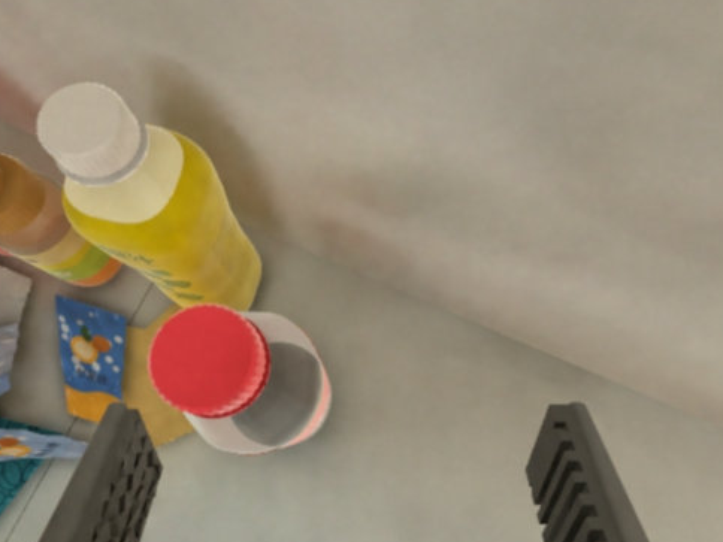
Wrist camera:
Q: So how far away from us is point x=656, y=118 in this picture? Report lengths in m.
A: From where the picture was taken, point x=656, y=118 is about 0.138 m away.
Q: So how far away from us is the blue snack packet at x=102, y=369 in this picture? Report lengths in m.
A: From where the picture was taken, the blue snack packet at x=102, y=369 is about 0.354 m away.
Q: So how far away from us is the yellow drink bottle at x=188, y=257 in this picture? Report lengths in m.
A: From where the picture was taken, the yellow drink bottle at x=188, y=257 is about 0.242 m away.
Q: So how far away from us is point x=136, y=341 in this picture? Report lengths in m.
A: From where the picture was taken, point x=136, y=341 is about 0.368 m away.
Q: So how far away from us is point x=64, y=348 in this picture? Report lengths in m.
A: From where the picture was taken, point x=64, y=348 is about 0.357 m away.
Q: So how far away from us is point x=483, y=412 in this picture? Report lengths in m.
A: From where the picture was taken, point x=483, y=412 is about 0.364 m away.
